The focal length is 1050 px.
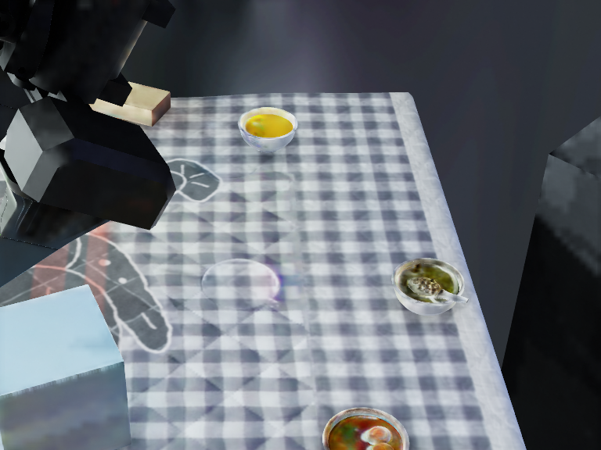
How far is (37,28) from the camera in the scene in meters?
0.425

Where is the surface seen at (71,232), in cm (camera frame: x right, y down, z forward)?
(-10.0, 0.3, 45.6)

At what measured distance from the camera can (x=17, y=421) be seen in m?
0.480

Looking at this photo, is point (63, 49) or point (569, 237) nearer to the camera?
point (63, 49)

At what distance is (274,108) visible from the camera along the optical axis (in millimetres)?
743

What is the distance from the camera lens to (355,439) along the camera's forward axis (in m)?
0.512

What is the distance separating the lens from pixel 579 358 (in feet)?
2.676

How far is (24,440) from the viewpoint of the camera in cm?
48.8

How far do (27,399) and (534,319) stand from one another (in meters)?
0.471

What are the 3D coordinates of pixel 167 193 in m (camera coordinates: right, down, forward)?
(-0.053, -0.013, 0.423)

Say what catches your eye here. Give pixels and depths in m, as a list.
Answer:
- small bowl (420, 296): 0.595 m

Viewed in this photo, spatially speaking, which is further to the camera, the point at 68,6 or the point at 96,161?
the point at 68,6

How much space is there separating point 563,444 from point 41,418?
521 mm

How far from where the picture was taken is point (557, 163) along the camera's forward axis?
2.449 ft

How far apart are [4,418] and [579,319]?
0.473 metres

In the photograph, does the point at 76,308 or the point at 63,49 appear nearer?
the point at 63,49

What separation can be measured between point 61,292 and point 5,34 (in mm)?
153

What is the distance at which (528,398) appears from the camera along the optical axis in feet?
2.872
